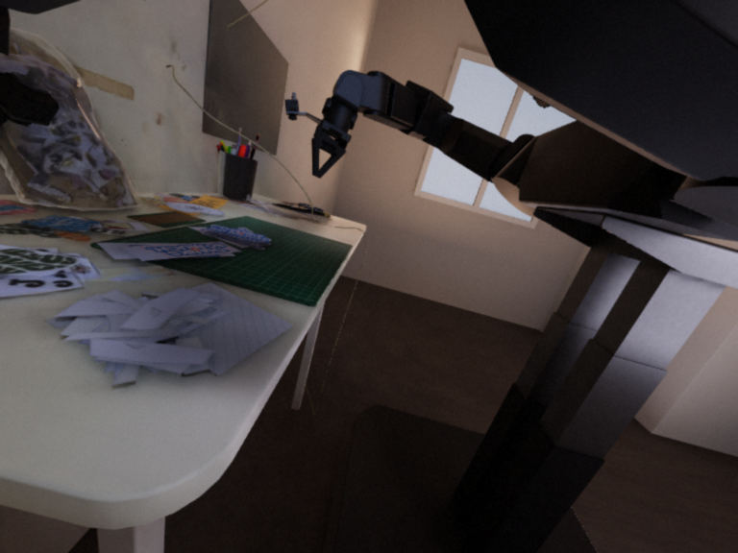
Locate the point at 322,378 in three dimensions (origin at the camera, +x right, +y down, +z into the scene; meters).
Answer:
(-0.218, 0.478, 1.255)

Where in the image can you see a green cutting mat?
(282,268)

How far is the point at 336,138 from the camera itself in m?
0.61

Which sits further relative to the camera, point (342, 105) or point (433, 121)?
point (433, 121)

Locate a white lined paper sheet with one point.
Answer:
(238, 343)

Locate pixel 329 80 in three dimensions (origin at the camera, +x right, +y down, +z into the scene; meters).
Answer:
(-0.206, -1.013, 1.385)

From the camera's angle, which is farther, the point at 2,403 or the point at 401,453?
the point at 401,453

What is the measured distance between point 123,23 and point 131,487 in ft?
2.03

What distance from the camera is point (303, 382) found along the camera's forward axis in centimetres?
101.5

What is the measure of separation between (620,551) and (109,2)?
1820mm

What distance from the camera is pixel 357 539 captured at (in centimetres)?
52.5

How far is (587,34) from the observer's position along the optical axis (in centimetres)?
11.4

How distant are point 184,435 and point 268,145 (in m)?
1.01

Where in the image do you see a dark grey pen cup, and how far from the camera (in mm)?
[237,178], 657 mm

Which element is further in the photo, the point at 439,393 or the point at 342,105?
the point at 439,393

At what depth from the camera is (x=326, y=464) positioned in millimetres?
890

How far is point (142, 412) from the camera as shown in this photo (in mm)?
122

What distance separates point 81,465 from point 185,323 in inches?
3.73

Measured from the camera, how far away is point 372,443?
73.0cm

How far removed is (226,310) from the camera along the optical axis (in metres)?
0.21
